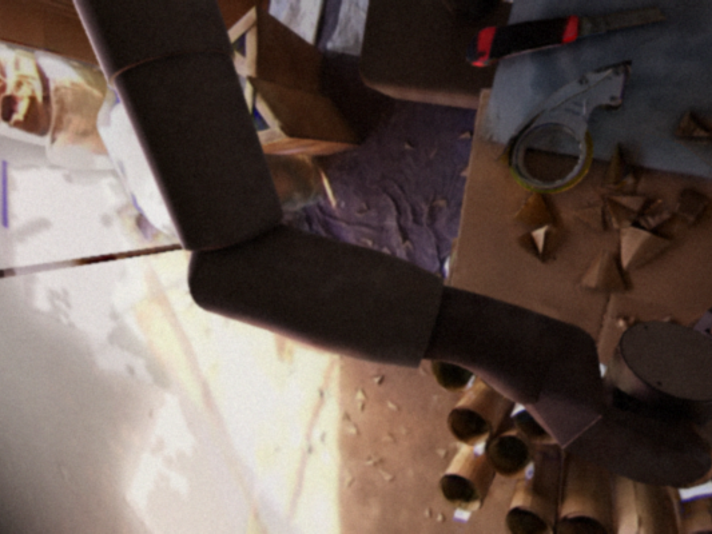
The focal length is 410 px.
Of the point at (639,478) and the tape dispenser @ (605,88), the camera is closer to the point at (639,478).
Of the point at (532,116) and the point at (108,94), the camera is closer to the point at (532,116).
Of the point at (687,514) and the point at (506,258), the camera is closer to the point at (506,258).
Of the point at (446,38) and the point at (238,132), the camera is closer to the point at (238,132).
